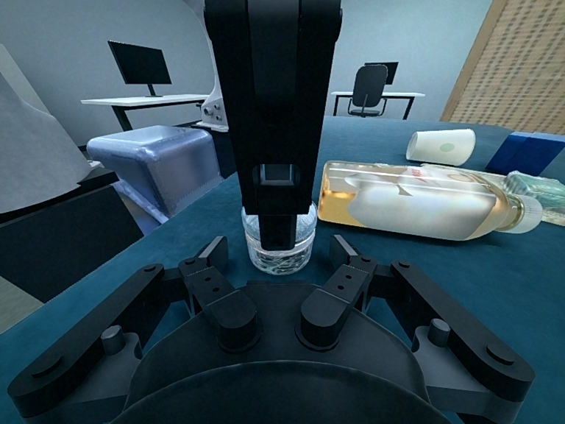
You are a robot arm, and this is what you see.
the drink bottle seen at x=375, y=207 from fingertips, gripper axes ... 9.0 centimeters to the right, 2.7 centimeters up, 1.6 centimeters forward
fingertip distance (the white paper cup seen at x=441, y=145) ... 36.4 centimeters
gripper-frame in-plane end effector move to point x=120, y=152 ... 31.9 centimeters to the left, 9.2 centimeters up
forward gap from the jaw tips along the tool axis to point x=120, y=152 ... 23.8 centimeters
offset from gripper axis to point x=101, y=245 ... 28.4 centimeters to the left, 5.8 centimeters down
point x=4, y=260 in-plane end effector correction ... 31.7 centimeters to the left, 4.0 centimeters down
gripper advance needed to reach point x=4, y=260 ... 4.8 centimeters
